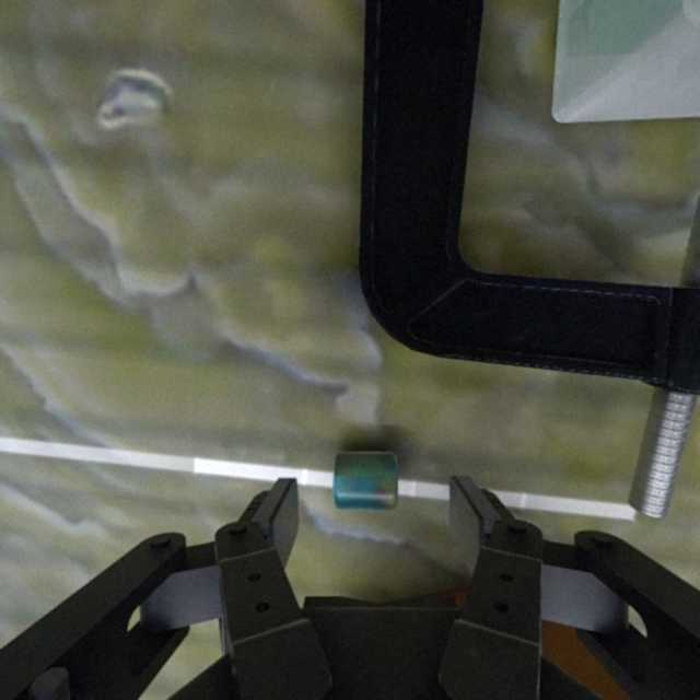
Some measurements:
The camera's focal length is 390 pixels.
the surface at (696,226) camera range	13 cm
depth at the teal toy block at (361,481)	16 cm
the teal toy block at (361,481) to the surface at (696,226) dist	15 cm
